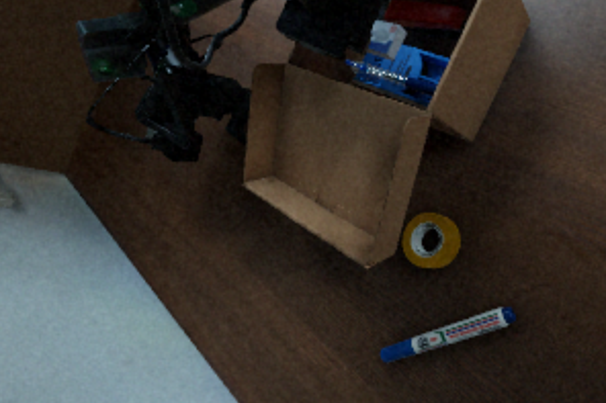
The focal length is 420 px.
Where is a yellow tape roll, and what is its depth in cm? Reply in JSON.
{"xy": [410, 232], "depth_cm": 42.6}
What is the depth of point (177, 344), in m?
0.596
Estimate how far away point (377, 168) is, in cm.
39.1
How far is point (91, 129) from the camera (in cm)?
92.3
